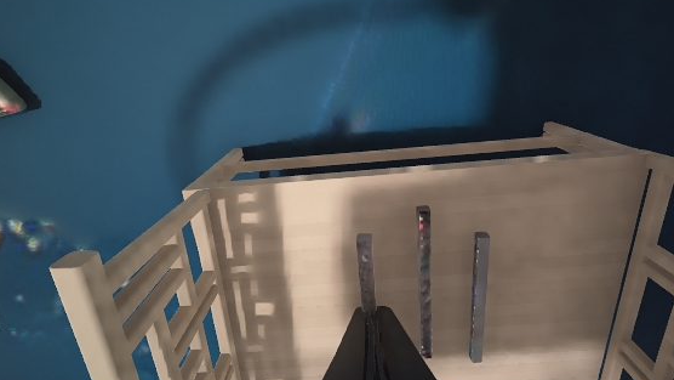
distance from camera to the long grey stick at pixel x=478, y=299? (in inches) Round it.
4
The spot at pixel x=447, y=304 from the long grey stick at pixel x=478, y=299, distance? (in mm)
10
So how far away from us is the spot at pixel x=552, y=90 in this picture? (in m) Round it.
0.13
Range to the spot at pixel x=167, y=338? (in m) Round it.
0.08
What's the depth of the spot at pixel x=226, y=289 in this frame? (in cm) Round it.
11
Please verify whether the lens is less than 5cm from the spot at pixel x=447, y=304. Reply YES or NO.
NO
